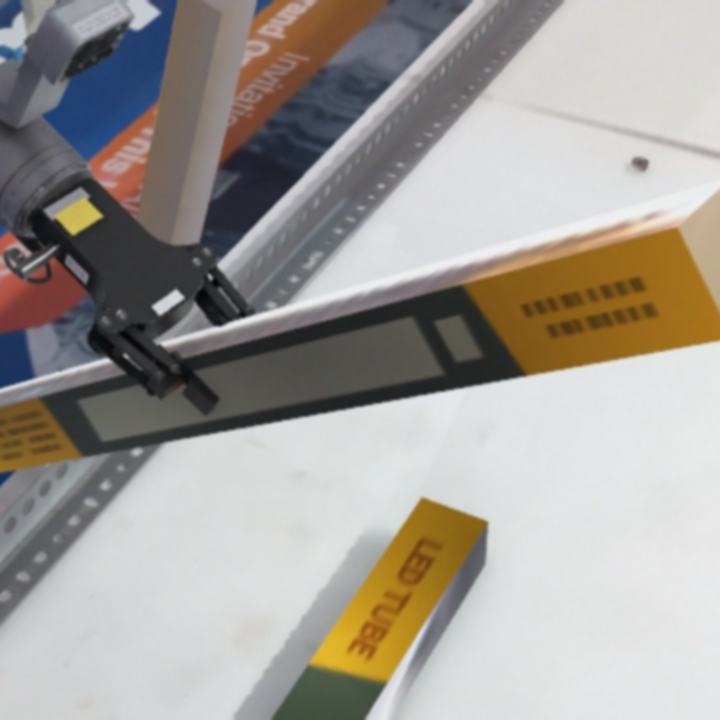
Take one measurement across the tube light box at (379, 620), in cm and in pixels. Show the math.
Physical size ≈ 6.2 cm
Edge pixels: (351, 601), (430, 654)
Apparent size = √((430 − 351)² + (654 − 601)²) = 95 px
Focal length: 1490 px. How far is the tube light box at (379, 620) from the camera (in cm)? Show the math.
Distance from the camera = focal length × physical size ÷ apparent size = 1490 × 6.2 ÷ 95 = 97.2 cm
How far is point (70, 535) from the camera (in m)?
1.028
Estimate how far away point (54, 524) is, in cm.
103.7
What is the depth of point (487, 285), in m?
0.631
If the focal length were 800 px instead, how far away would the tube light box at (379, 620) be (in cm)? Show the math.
Distance from the camera = focal length × physical size ÷ apparent size = 800 × 6.2 ÷ 95 = 52.2 cm
